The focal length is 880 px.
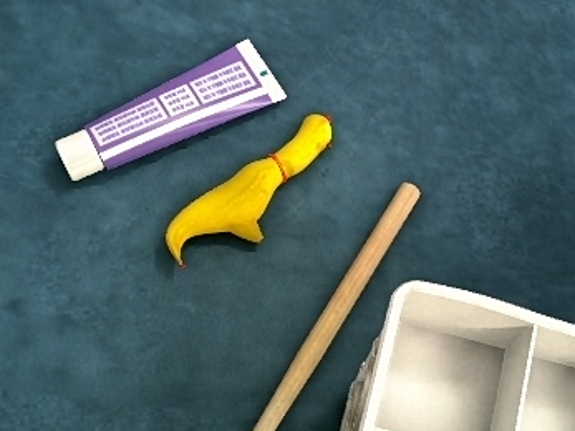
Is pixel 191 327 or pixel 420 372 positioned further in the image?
pixel 191 327

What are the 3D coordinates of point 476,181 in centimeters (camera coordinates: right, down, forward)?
(13.7, -2.5, 63.7)

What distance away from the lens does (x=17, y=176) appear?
62.6 cm

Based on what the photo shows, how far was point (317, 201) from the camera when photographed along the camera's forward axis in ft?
2.058

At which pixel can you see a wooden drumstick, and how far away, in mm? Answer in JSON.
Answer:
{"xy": [309, 353], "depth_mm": 571}

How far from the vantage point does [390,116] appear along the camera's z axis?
65.4 cm

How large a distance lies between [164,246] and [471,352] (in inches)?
10.89

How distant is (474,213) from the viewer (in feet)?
2.059

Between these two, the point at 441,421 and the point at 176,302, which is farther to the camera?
the point at 176,302

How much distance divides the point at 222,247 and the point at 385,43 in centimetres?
20.5

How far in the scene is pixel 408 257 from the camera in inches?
24.16

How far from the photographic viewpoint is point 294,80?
662 millimetres

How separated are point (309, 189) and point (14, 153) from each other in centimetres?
21.0

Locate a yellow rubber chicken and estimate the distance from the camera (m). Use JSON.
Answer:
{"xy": [247, 186], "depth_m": 0.597}

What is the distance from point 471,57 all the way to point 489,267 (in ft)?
0.556

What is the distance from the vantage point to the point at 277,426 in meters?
0.568

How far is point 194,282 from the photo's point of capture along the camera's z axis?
603mm

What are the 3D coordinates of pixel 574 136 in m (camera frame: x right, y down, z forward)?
(0.214, -0.059, 0.653)

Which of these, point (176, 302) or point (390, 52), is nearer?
point (176, 302)
